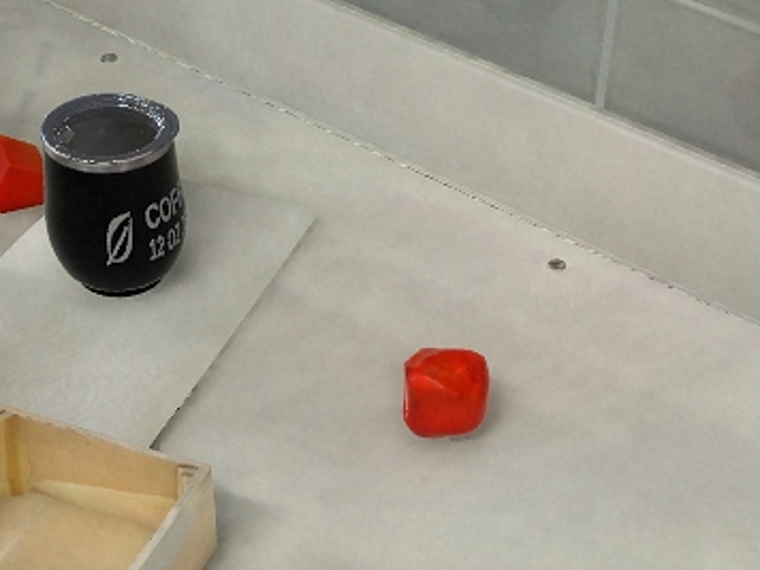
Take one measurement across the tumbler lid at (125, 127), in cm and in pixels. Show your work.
True size: about 8.3 cm
Edges: (42, 127), (178, 127)
Apparent size = 178 - 42 = 136 px
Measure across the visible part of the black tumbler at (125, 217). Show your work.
True size: about 8.7 cm
Edges: (45, 219), (185, 217)
Apparent size = sqrt((185 - 45)^2 + (219 - 217)^2) = 140 px
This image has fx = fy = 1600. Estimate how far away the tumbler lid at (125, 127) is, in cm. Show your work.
Depth = focal length * true size / apparent size = 1600 * 8.3 / 136 = 97.6 cm
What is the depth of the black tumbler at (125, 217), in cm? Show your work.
Depth = focal length * true size / apparent size = 1600 * 8.7 / 140 = 99.4 cm
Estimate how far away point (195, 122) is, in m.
1.229
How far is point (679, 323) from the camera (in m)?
1.090
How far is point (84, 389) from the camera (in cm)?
98.1
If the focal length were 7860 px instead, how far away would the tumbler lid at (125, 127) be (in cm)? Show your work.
Depth = focal length * true size / apparent size = 7860 * 8.3 / 136 = 479.7 cm
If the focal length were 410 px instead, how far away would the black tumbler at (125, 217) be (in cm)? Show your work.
Depth = focal length * true size / apparent size = 410 * 8.7 / 140 = 25.5 cm
